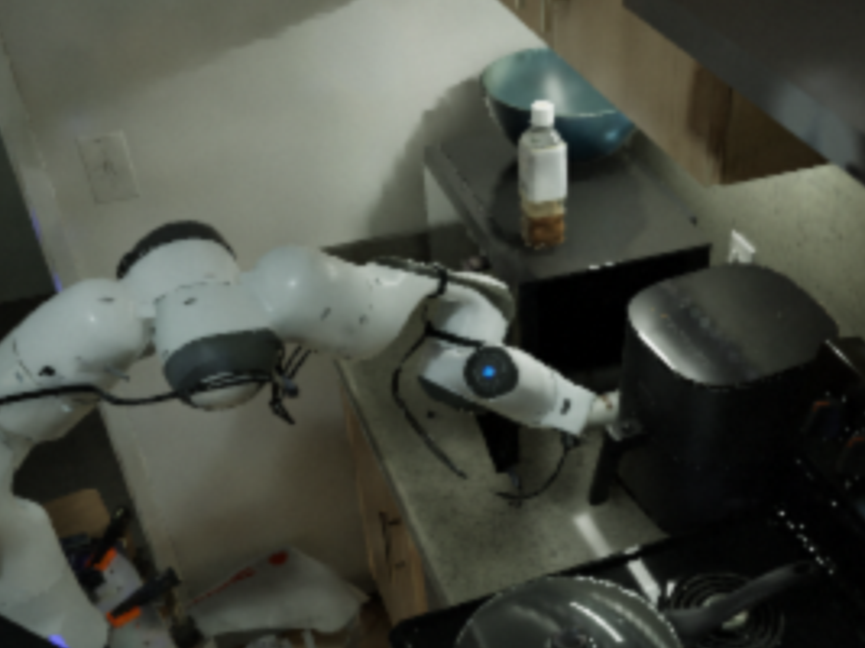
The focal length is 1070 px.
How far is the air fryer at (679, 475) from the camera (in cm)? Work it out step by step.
Real size ≈ 22.0 cm
Opposite edges: (601, 447), (751, 501)
Size in the image = √((751 − 601)² + (501 − 447)²) = 159 px
Depth = focal length × real size ÷ size in the image = 1070 × 22.0 ÷ 159 = 148.1 cm
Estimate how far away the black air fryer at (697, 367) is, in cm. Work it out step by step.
Real size ≈ 24.3 cm
Opposite edges: (625, 343), (795, 401)
Size in the image = √((795 − 625)² + (401 − 343)²) = 180 px
Depth = focal length × real size ÷ size in the image = 1070 × 24.3 ÷ 180 = 144.4 cm
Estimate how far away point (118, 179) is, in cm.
172.4
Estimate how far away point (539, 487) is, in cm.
163.2
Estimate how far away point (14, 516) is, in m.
1.209
